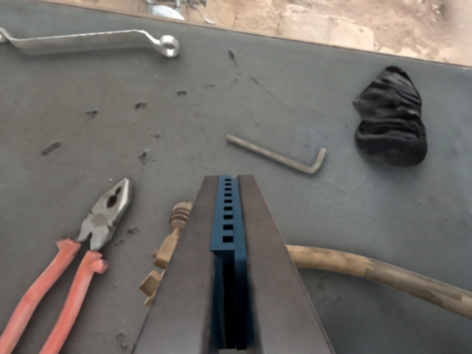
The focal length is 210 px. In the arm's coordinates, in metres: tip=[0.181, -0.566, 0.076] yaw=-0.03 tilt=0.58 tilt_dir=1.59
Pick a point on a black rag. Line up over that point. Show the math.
Black rag: at (395, 105)
Spot straight below the gripper: (234, 223)
Gap right in the picture ~ 0.185 m
Gap up in the picture ~ 0.125 m
Picture right, in the arm's axes = (cos(yaw), sin(yaw)) = (cos(-0.03), sin(-0.03)) = (1.000, -0.030)
Picture up, in the arm's axes = (-sin(yaw), cos(yaw)) = (0.030, 1.000)
Move = gap right * picture right + gap up * picture up = 0.185 * (1.000, -0.030) + 0.125 * (0.030, 1.000) = (0.189, 0.119) m
Goal = tip + move = (0.181, -0.566) + (0.189, 0.119) = (0.370, -0.447) m
Length of the move = sqrt(0.189**2 + 0.119**2) = 0.223 m
Already lined up (within 0.02 m)? 0.223 >= 0.02, so no
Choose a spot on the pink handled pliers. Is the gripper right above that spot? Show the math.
Pink handled pliers: at (102, 217)
Spot straight below the gripper: (234, 223)
Gap right in the picture ~ -0.141 m
Gap up in the picture ~ 0.010 m
Picture right, in the arm's axes = (cos(yaw), sin(yaw)) = (cos(-0.03), sin(-0.03)) = (1.000, -0.030)
Picture up, in the arm's axes = (-sin(yaw), cos(yaw)) = (0.030, 1.000)
Move = gap right * picture right + gap up * picture up = -0.141 * (1.000, -0.030) + 0.010 * (0.030, 1.000) = (-0.141, 0.014) m
Goal = tip + move = (0.181, -0.566) + (-0.141, 0.014) = (0.040, -0.552) m
Length of the move = sqrt((-0.141)**2 + 0.014**2) = 0.142 m
Lined up (within 0.02 m)? 0.142 >= 0.02, so no
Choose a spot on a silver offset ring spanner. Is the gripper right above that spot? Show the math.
Silver offset ring spanner: at (117, 35)
Spot straight below the gripper: (234, 223)
Gap right in the picture ~ -0.148 m
Gap up in the picture ~ 0.248 m
Picture right, in the arm's axes = (cos(yaw), sin(yaw)) = (cos(-0.03), sin(-0.03)) = (1.000, -0.030)
Picture up, in the arm's axes = (-sin(yaw), cos(yaw)) = (0.030, 1.000)
Move = gap right * picture right + gap up * picture up = -0.148 * (1.000, -0.030) + 0.248 * (0.030, 1.000) = (-0.141, 0.252) m
Goal = tip + move = (0.181, -0.566) + (-0.141, 0.252) = (0.040, -0.314) m
Length of the move = sqrt((-0.141)**2 + 0.252**2) = 0.289 m
Lined up (within 0.02 m)? 0.289 >= 0.02, so no
